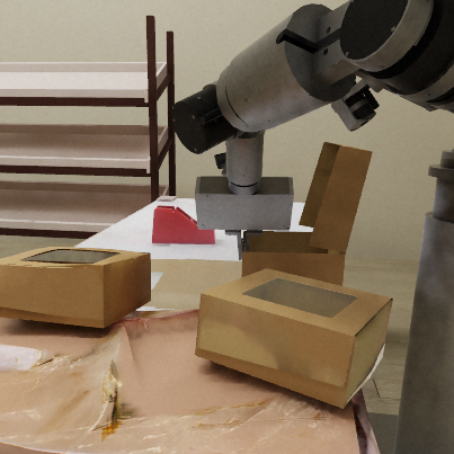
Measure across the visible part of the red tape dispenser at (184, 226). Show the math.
Real size ≈ 8.8 cm
Opposite edges: (183, 244), (185, 211)
Apparent size = √((185 - 183)² + (244 - 211)²) = 33 px
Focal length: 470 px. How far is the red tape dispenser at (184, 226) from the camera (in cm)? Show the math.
Depth = focal length · real size / apparent size = 470 · 8.8 / 33 = 125.3 cm
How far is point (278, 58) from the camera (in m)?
0.417
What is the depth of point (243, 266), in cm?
75.1
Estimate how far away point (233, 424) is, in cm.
41.5
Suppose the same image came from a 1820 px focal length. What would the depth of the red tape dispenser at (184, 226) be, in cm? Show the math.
Depth = focal length · real size / apparent size = 1820 · 8.8 / 33 = 485.3 cm
